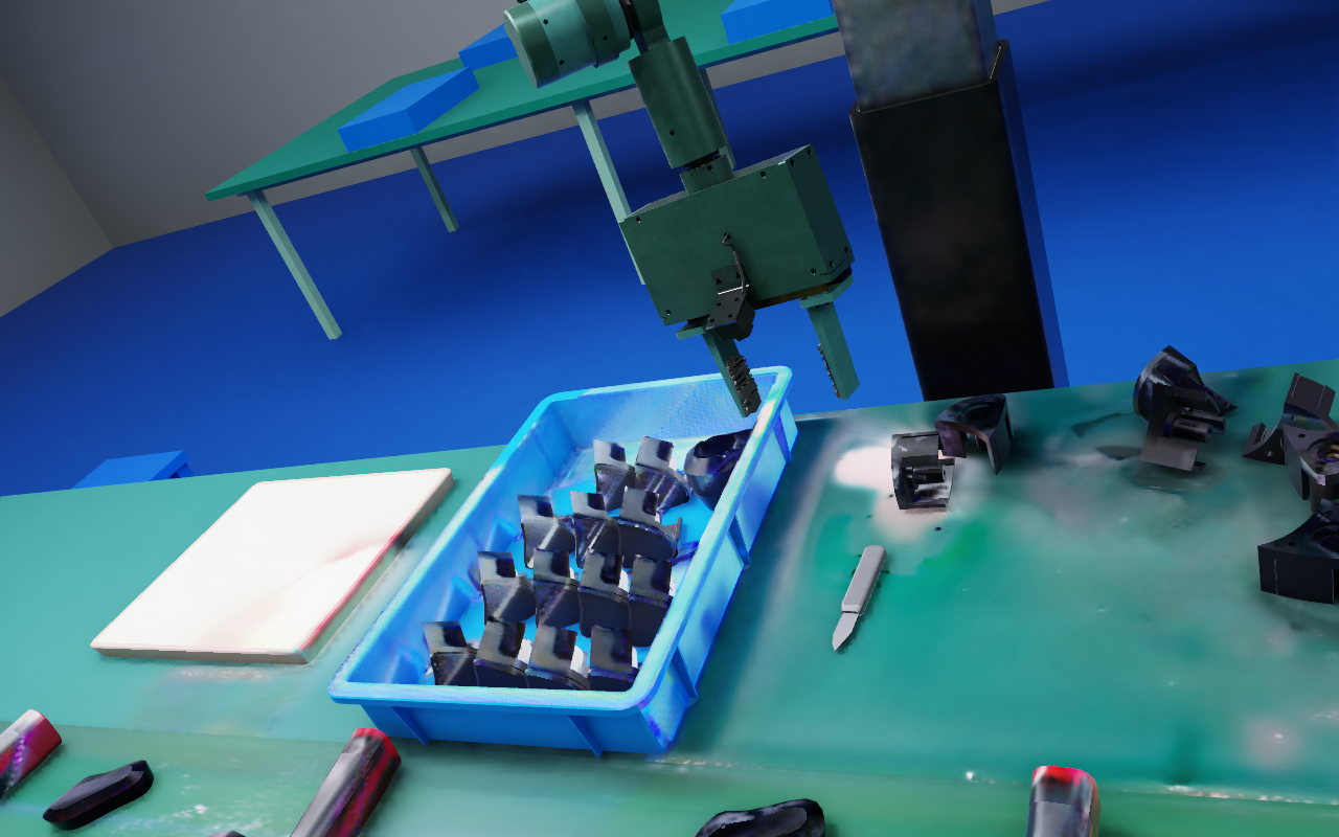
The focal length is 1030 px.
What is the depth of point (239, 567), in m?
1.202
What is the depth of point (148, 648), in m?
1.119
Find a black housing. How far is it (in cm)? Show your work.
Location: (1164, 453)
Opposite edges: (1177, 468), (1192, 389)
Size in pixels = sqrt((1192 - 1177)^2 + (468 - 389)^2) = 80 px
Actual size ≈ 6.3 cm
Depth = focal length * actual size / size in pixels = 1030 * 6.3 / 80 = 81.1 cm
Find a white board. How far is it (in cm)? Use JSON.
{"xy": [322, 546], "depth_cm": 117.6}
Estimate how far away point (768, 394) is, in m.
1.016
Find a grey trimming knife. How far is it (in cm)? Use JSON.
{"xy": [862, 590], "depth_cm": 82.7}
